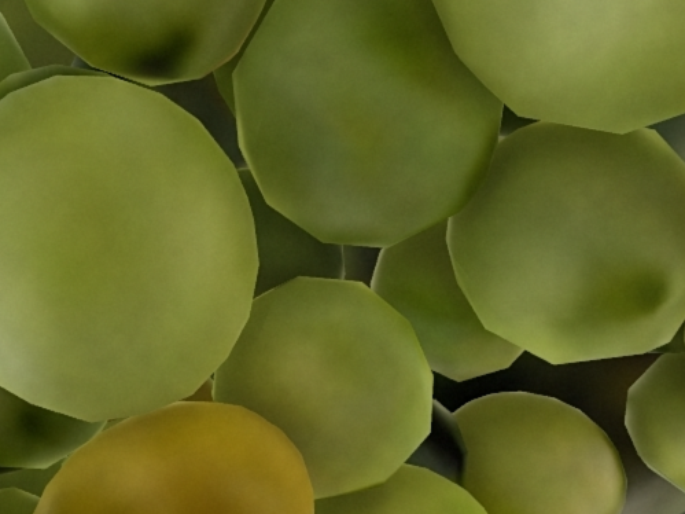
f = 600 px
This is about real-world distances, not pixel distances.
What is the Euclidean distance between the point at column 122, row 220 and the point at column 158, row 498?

That's roughly 3.0 centimetres.

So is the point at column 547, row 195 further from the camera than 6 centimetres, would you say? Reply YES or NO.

YES

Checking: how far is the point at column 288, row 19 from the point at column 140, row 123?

It's about 2.5 centimetres.

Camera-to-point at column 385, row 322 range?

The camera is 8.6 centimetres from the point at column 385, row 322.

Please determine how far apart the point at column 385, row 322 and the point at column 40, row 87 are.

Looks like 5.2 centimetres.

